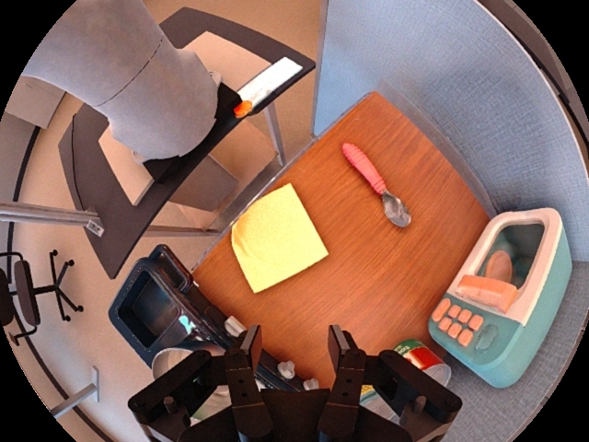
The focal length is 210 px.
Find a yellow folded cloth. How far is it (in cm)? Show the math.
Location: (284, 239)
Endpoints: (237, 258), (310, 218)
Size in the image = sqrt((310 - 237)^2 + (258 - 218)^2) = 83 px
Actual size ≈ 10.4 cm
Distance from the camera = focal length * actual size / size in the image = 210 * 10.4 / 83 = 26.3 cm
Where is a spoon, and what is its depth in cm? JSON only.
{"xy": [394, 205], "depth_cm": 26.6}
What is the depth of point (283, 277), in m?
0.258
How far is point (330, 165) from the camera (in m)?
0.273
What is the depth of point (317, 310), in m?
0.262
